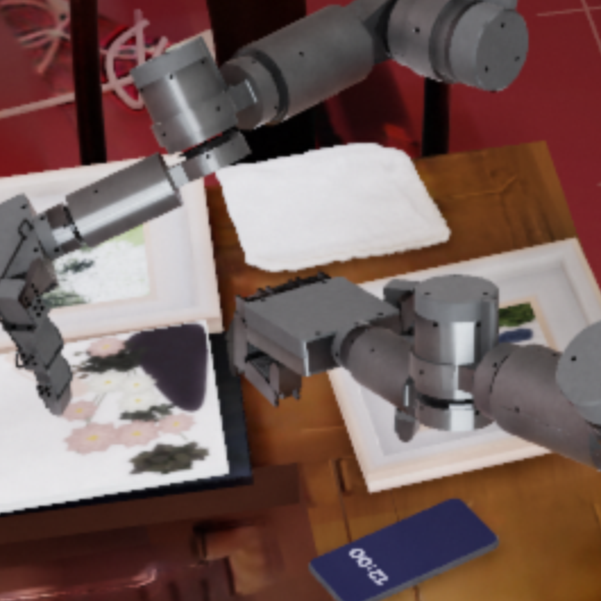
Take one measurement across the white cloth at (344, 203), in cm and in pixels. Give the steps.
Actual size: about 18.7 cm
Endpoints: (233, 224), (425, 188)
Size in pixels = sqrt((425 - 233)^2 + (224 - 188)^2) = 195 px
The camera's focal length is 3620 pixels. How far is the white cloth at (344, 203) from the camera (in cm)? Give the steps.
Depth = focal length * actual size / size in pixels = 3620 * 18.7 / 195 = 347.1 cm
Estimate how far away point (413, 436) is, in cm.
316.6
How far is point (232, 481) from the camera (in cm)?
312.2
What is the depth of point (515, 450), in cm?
313.5
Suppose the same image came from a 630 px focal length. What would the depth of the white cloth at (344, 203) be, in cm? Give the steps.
Depth = focal length * actual size / size in pixels = 630 * 18.7 / 195 = 60.4 cm
